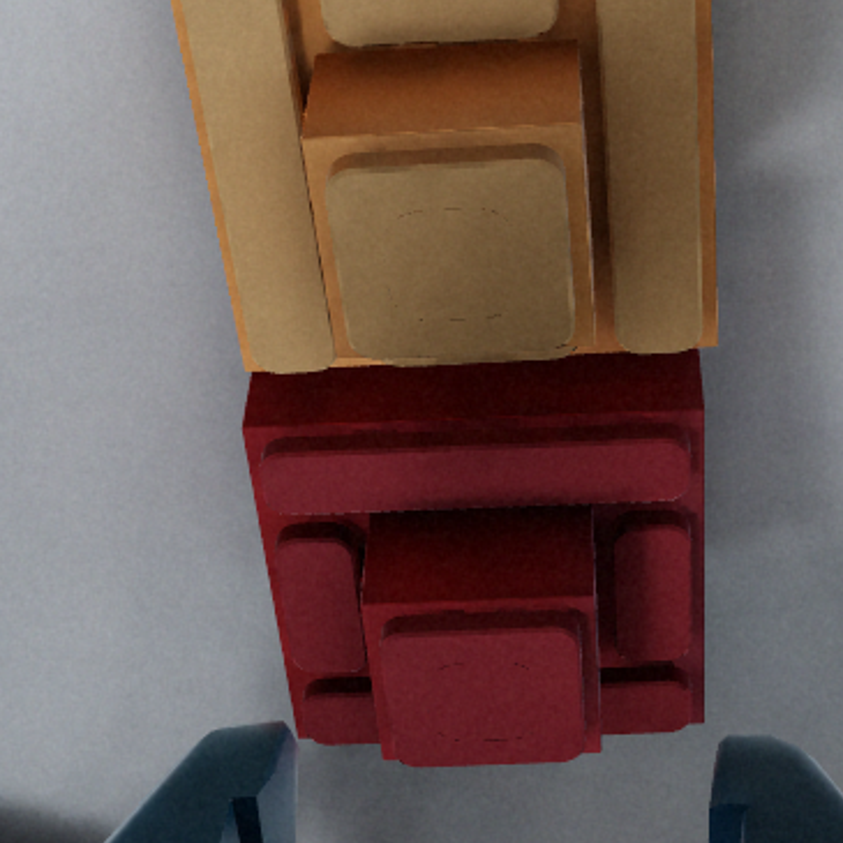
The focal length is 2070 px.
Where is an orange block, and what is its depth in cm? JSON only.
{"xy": [541, 77], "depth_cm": 12.0}
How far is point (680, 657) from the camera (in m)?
0.155
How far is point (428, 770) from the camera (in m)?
0.194
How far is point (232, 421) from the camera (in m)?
0.167
